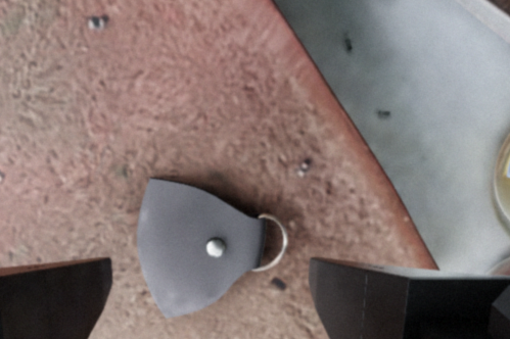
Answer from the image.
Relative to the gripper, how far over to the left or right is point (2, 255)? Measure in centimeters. 8.9 cm to the left
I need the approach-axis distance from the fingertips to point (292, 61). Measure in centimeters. 2.4 cm
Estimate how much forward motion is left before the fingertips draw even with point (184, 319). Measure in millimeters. 25 mm
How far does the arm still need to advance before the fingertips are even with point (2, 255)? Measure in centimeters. 2.6 cm
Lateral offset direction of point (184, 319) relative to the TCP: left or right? left
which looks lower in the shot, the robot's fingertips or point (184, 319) point (184, 319)
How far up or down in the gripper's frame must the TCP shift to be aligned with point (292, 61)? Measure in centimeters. 7.3 cm up
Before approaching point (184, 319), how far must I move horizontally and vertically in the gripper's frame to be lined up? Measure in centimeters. 1.2 cm to the left and 3.6 cm down
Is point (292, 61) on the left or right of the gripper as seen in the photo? right
